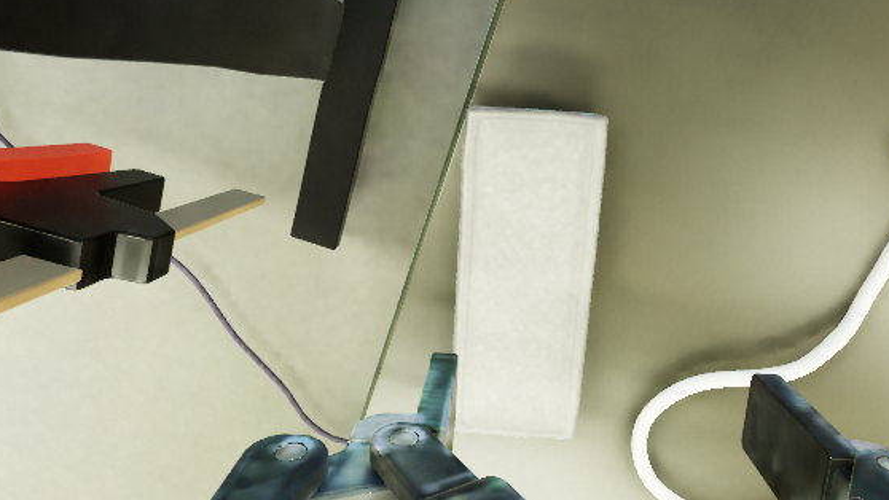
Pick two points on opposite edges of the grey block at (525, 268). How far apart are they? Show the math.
Physical size: about 12.5 cm
Edges: (513, 436), (537, 109)
Apparent size = sqrt((537 - 513)^2 + (436 - 109)^2) = 328 px
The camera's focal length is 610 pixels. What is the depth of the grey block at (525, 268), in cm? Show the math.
Distance = focal length * physical size / apparent size = 610 * 12.5 / 328 = 23.2 cm
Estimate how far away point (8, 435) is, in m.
1.085
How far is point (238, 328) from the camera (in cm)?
104.0
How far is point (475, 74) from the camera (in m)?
0.240
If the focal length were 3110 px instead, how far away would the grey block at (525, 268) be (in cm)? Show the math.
Distance = focal length * physical size / apparent size = 3110 * 12.5 / 328 = 118.5 cm
